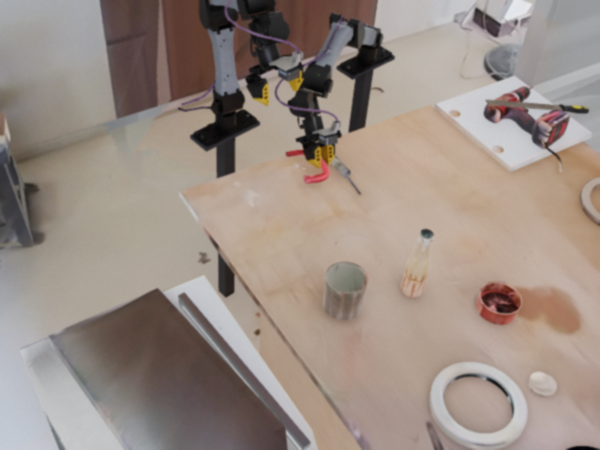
1. Estimate how far from the lens the white ring @ (445,420) is. Use cm. Number only.
168
2. Estimate how far from the lens the red cordless drill @ (544,137) is. Use cm. Number only.
234
3. Estimate how far from the lens the dark strip @ (224,346) is. Use cm. Number only.
180
4. Estimate how far from the lens the spot at (240,405) is. Use cm. Number only.
169
